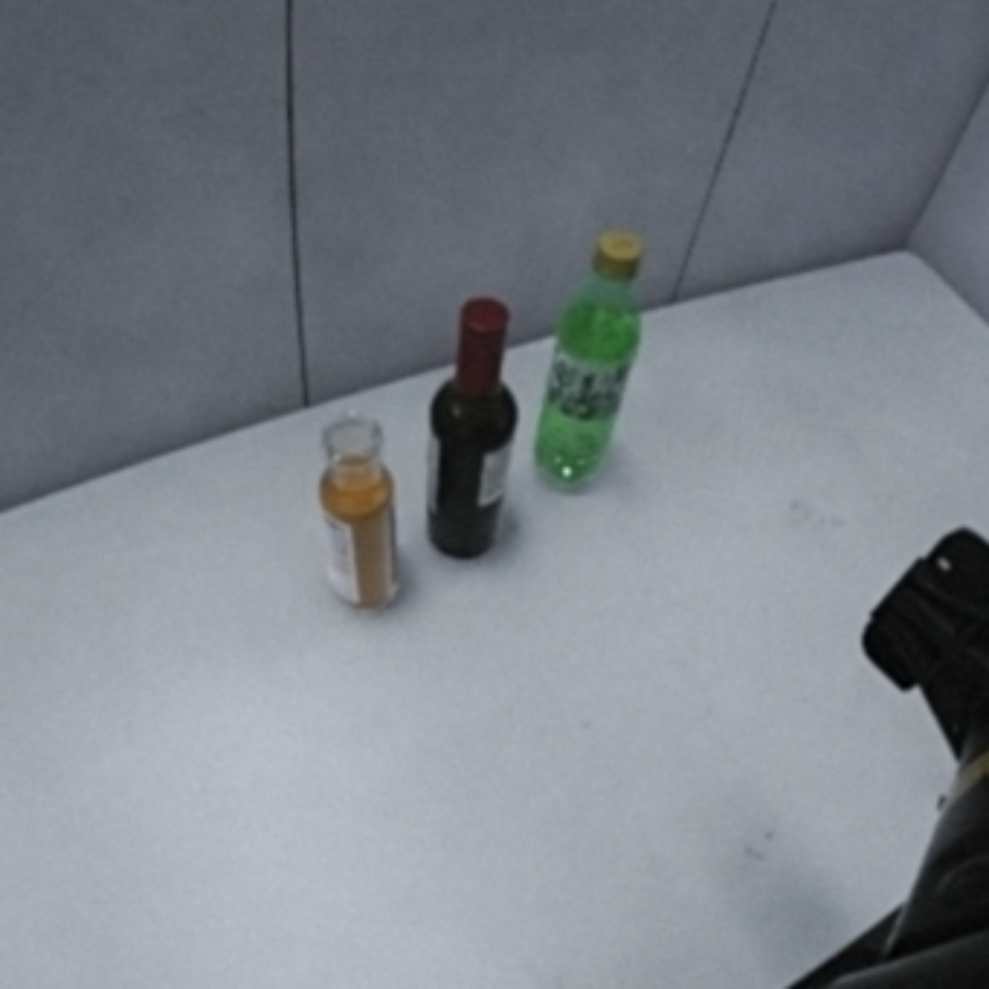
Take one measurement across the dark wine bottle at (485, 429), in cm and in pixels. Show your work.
Physical size ≈ 5.8 cm
Opposite edges: (429, 426), (516, 432)
Size in pixels = √((516 - 429)² + (432 - 426)²) = 87 px
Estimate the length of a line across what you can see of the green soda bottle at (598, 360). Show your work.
Physical size ≈ 6.1 cm
Opposite edges: (551, 349), (632, 369)
Size in pixels = √((632 - 551)² + (369 - 349)²) = 83 px
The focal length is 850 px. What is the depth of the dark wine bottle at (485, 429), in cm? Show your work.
Distance from the camera = focal length × physical size / size in pixels = 850 × 5.8 / 87 = 56.7 cm
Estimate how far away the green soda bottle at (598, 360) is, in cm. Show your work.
Distance from the camera = focal length × physical size / size in pixels = 850 × 6.1 / 83 = 62.5 cm
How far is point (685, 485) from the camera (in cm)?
74.9
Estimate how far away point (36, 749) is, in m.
0.52
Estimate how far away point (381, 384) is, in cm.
76.6
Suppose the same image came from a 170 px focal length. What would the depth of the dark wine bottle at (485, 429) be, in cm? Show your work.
Distance from the camera = focal length × physical size / size in pixels = 170 × 5.8 / 87 = 11.3 cm
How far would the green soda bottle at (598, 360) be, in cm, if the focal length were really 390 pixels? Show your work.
Distance from the camera = focal length × physical size / size in pixels = 390 × 6.1 / 83 = 28.7 cm
